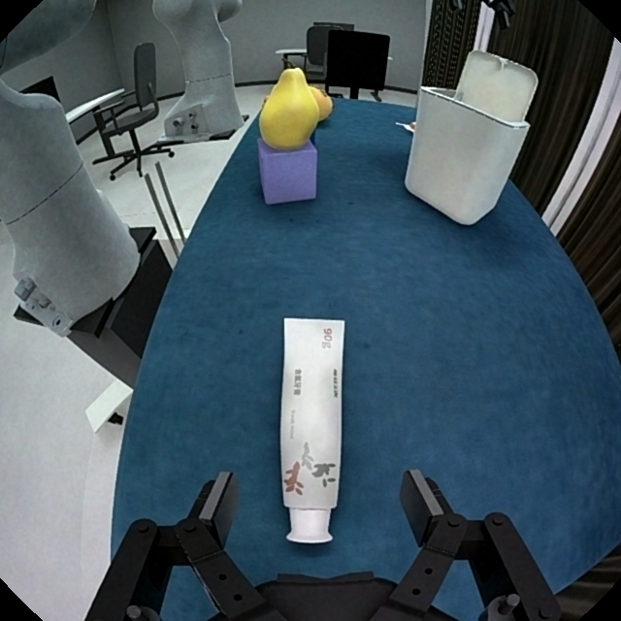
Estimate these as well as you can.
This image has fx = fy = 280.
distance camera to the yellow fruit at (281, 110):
26.1cm.
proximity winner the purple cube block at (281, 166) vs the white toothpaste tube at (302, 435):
The white toothpaste tube.
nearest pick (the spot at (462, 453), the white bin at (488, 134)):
The spot at (462, 453).
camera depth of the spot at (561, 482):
15.6cm.
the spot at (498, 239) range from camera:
34.4cm.
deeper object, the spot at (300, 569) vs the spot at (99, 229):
The spot at (99, 229).
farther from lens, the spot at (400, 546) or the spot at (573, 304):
The spot at (573, 304).
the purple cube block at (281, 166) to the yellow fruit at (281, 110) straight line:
7.5cm.
